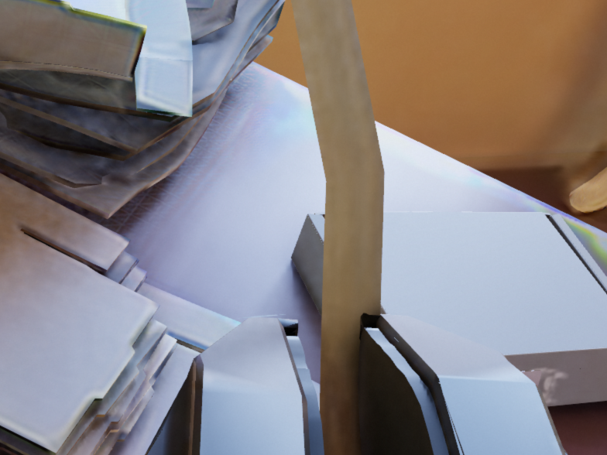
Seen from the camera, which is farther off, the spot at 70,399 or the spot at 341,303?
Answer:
spot at 70,399
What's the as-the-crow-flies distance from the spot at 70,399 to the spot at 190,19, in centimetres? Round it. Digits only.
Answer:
20
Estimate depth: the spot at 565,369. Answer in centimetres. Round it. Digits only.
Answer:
46
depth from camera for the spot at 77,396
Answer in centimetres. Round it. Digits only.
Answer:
35
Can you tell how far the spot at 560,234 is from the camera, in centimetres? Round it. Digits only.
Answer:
52
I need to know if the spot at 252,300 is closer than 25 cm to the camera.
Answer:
No
